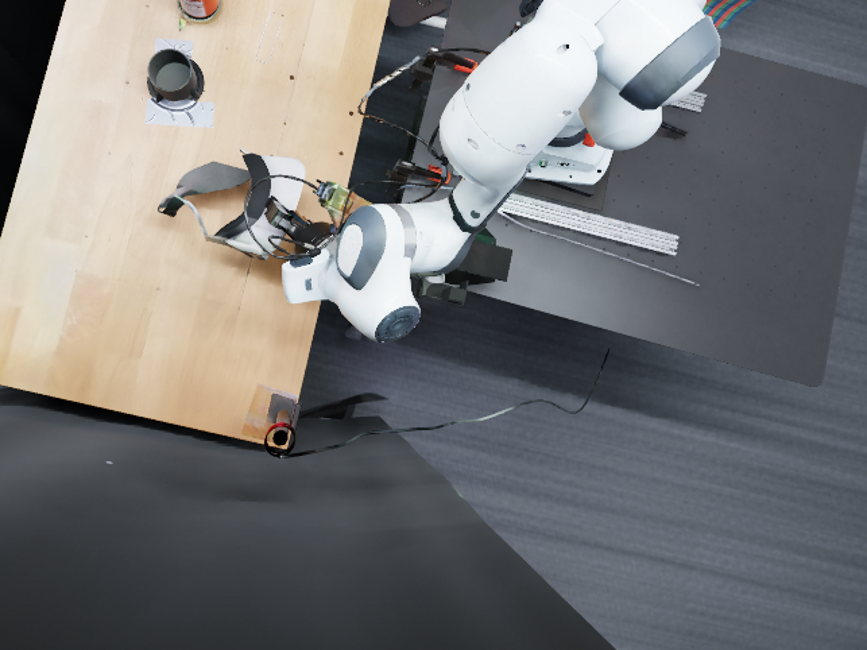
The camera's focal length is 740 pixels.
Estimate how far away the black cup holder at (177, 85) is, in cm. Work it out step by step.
Actual size ~ 10.1 cm
Edges: (148, 76), (202, 74)
Size in pixels = sqrt((202 - 148)**2 + (76 - 74)**2) = 54 px
Depth = focal length * actual size / size in pixels = 740 * 10.1 / 54 = 138.4 cm
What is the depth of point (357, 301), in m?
0.980
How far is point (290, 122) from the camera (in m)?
1.411
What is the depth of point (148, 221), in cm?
137.4
